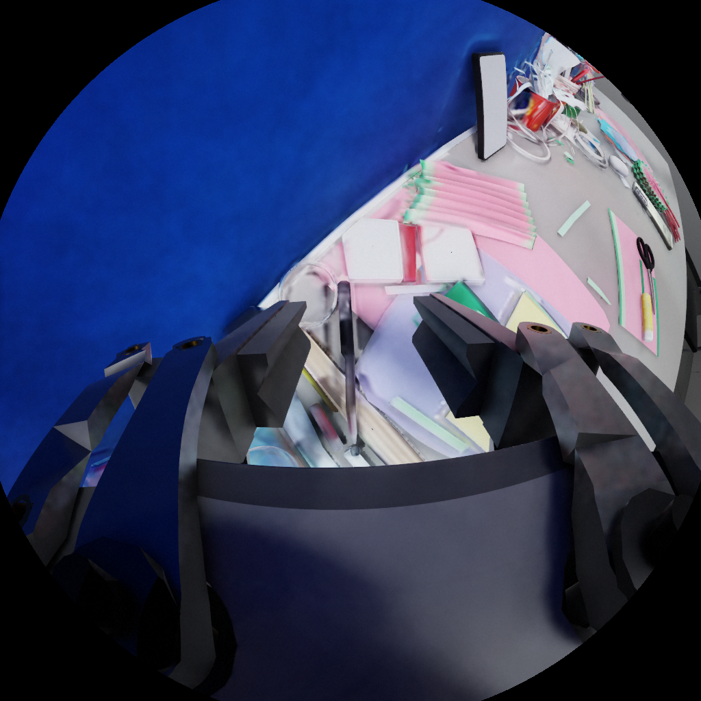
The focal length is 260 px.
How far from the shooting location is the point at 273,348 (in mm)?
61

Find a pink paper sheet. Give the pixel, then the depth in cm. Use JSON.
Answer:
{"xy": [550, 271], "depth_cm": 21.6}

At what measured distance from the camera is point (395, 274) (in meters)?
0.211

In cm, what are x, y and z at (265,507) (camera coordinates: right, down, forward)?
(-0.7, 1.4, 1.9)

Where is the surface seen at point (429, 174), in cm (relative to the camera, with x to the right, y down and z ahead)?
(8.5, -18.9, 22.4)

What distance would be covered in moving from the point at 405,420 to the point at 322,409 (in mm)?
70

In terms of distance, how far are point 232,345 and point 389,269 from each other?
0.586 feet

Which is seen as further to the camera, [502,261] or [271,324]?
[502,261]

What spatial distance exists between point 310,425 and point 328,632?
211 mm

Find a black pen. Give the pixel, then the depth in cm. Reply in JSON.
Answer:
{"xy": [348, 328], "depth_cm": 20.7}

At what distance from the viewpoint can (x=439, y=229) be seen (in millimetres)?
215

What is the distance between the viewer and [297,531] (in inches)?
0.66

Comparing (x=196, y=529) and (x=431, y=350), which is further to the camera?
(x=431, y=350)

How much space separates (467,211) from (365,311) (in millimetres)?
153

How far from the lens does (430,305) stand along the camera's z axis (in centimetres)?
8.8

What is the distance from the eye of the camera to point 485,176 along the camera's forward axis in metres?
0.222

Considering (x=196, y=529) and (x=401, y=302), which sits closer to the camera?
(x=196, y=529)

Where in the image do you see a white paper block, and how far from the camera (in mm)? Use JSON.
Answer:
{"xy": [372, 237], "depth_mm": 215}

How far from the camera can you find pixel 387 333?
0.704 feet

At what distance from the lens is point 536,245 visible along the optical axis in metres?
0.220
